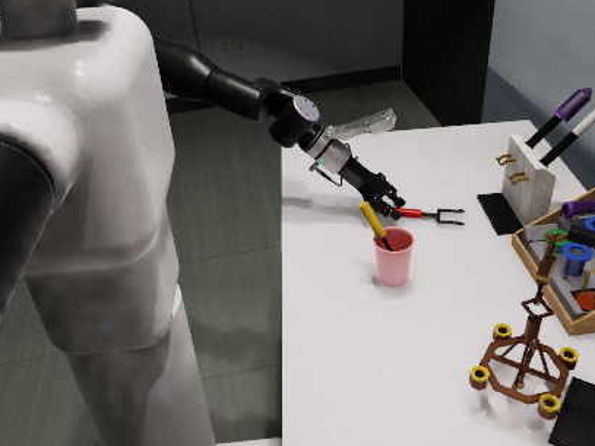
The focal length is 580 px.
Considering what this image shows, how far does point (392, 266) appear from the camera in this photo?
943 mm

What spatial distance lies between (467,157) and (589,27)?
1.316 ft

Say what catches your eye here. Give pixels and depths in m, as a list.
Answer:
- stick [570,141]: 0.977 m
- rack [527,203]: 1.034 m
- fork [405,214]: 1.120 m
- pink cup [399,262]: 0.937 m
- chandelier [548,405]: 0.710 m

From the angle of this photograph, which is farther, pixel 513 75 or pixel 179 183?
pixel 179 183

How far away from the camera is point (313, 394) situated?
816mm

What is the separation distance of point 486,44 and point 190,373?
6.559 ft

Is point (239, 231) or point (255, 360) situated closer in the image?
point (255, 360)

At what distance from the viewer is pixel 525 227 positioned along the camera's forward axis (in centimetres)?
100.8

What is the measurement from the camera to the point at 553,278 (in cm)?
89.9

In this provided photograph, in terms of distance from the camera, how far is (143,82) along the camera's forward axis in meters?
0.632

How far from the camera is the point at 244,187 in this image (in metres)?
2.667

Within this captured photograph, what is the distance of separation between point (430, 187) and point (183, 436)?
27.01 inches

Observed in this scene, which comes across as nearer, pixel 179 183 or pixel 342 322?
pixel 342 322

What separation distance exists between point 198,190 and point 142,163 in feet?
6.928

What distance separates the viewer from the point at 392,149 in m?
1.349

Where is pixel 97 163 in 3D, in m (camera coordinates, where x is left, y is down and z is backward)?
(0.186, -0.056, -0.546)

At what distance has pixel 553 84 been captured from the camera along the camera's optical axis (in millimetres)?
1470

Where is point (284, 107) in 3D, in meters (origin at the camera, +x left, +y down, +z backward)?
(0.024, -0.217, -1.092)
